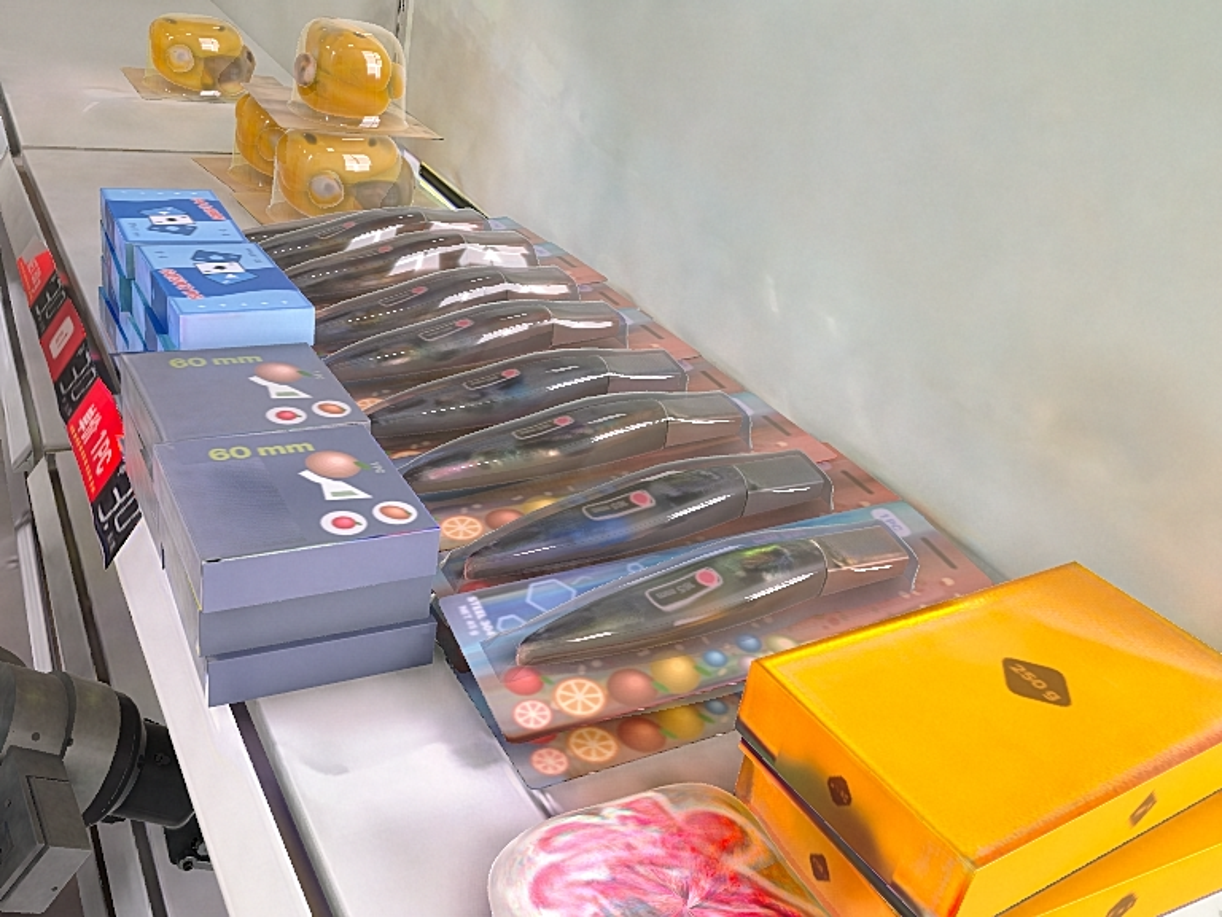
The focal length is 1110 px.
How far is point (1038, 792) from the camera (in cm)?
30.0
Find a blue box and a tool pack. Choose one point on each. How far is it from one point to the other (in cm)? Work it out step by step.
Blue box: at (244, 306), depth ≈ 48.8 cm
Tool pack: at (888, 561), depth ≈ 42.9 cm
Offset across the image ≈ 28.9 cm
Depth offset = 48.8 - 42.9 = 5.9 cm
Straight-line distance = √(offset across the image² + depth offset²) = √(28.9² + 5.9²) = 29.5 cm
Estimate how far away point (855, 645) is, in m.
0.35
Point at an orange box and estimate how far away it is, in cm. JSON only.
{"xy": [1009, 680], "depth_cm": 34.4}
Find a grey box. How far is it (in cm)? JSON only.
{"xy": [403, 607], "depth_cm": 39.5}
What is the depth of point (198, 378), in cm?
45.6
